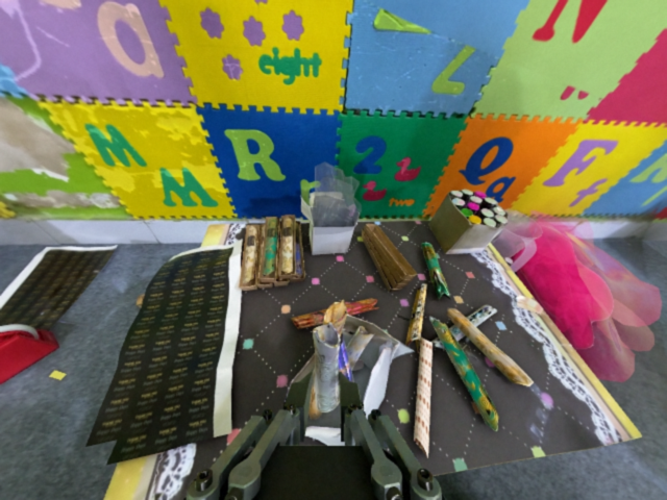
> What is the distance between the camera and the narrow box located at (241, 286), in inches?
approx. 13.3 in
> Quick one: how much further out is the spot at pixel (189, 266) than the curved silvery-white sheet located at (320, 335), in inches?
approx. 7.5 in
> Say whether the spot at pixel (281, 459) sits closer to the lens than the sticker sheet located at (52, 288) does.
yes
